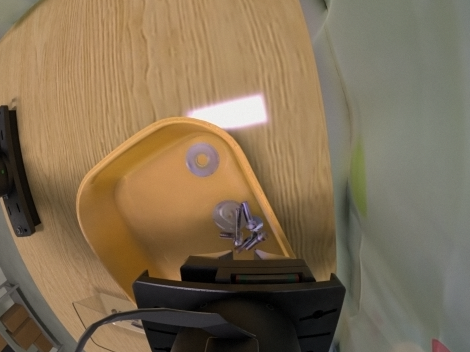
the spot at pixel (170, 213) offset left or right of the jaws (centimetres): left 7.4
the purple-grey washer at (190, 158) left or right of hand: left
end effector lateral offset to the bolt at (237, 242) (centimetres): left 0.6
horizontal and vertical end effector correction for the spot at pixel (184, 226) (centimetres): left 6.1, then up 2.0
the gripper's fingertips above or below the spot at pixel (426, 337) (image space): above
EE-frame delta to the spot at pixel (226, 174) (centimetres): left 1.6, then up 7.3, then forward 1.9
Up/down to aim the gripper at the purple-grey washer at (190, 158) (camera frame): up
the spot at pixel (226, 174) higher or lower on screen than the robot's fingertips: higher
